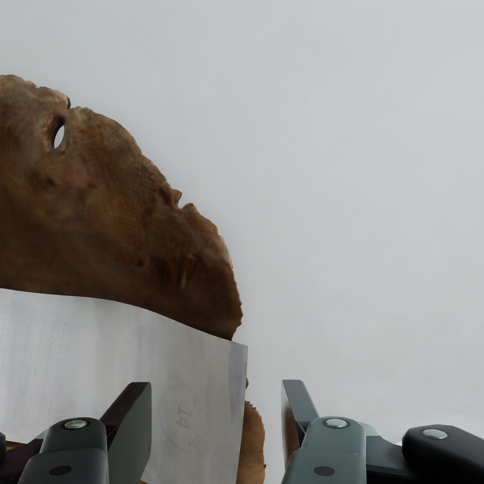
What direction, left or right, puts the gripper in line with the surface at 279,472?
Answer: Right!
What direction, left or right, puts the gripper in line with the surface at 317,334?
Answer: Right!
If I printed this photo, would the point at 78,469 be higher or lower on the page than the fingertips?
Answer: The point at 78,469 is lower in the photo.
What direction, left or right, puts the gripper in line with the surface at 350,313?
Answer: Right!
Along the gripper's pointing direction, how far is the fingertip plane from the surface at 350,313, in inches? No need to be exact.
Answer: Close to 4 inches.
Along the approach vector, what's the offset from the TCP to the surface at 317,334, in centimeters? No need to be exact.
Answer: 10 centimeters.
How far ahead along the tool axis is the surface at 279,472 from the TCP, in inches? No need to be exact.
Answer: Roughly 4 inches.
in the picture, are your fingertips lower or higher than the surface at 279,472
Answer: The fingertips are higher in the picture.
